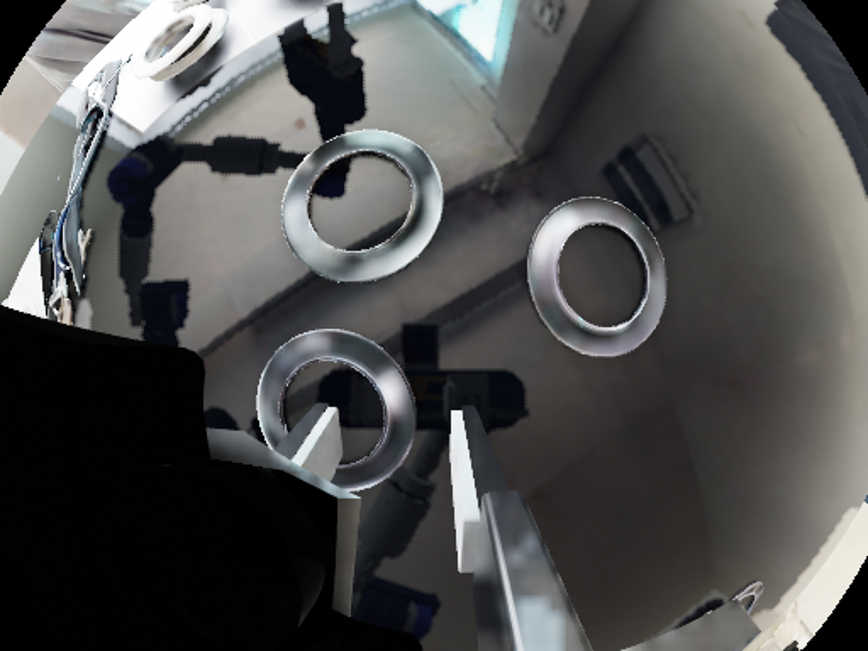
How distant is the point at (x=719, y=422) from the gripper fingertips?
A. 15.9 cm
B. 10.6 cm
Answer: A.
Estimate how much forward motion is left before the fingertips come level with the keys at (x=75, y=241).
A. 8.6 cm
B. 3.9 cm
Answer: B.
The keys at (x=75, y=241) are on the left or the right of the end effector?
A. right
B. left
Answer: B.
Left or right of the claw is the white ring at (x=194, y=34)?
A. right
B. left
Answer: B.
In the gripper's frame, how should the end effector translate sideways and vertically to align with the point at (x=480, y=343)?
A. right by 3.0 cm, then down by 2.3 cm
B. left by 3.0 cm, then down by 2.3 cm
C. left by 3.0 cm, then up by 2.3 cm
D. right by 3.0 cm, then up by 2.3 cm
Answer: D.
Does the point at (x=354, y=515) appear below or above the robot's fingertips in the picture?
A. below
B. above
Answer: A.
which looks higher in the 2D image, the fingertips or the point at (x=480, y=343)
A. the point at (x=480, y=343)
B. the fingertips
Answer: A.
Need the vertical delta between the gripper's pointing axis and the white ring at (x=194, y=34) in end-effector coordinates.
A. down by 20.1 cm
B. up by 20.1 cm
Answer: B.
